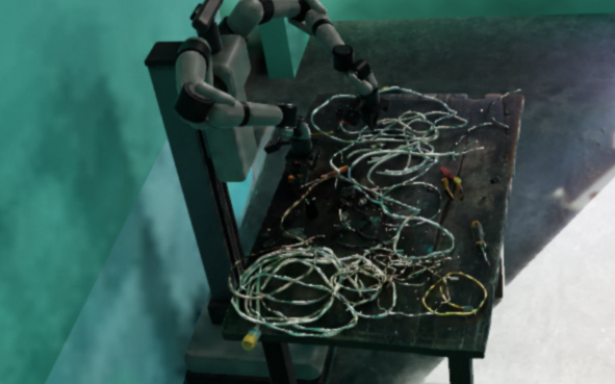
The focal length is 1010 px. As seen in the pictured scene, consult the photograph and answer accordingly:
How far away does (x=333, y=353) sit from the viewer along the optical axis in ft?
11.171

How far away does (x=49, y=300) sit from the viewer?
8.374ft

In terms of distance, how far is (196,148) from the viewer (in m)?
2.995

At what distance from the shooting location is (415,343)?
2489 millimetres

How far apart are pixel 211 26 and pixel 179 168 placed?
50.1 cm

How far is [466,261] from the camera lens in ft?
8.844

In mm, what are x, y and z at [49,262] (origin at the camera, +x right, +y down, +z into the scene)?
(-655, 180, 2552)

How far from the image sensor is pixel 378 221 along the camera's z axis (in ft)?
9.446

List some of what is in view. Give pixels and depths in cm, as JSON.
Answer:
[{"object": "white cable", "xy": [255, 333], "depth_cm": 256.0}]

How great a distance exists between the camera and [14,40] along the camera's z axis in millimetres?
2380

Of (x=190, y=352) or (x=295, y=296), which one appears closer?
(x=295, y=296)

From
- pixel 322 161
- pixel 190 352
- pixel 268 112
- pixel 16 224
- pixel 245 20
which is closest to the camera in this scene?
pixel 16 224

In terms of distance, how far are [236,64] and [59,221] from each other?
2.130 feet

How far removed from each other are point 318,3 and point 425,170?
59.8 cm

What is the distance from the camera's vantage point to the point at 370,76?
2.936 meters

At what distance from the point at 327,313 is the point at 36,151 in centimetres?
84.1

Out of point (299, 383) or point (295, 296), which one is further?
point (299, 383)

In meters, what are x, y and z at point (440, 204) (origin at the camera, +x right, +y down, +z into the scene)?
(0.381, 0.036, 2.898)
